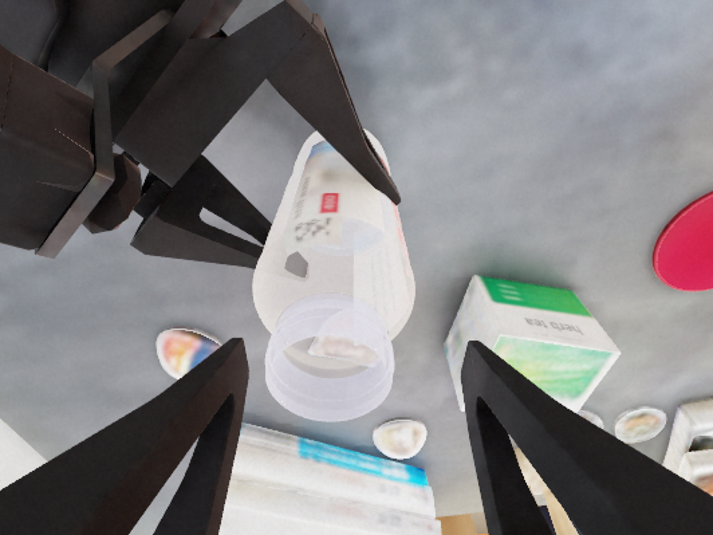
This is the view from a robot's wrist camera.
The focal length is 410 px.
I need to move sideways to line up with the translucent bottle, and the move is 6 mm left.
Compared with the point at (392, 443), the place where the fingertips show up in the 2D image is higher.
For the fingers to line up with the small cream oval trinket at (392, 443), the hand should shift 41 mm right.
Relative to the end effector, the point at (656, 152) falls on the right.
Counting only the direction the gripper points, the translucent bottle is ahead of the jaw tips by 25 mm.
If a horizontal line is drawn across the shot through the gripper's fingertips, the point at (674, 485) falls below it.
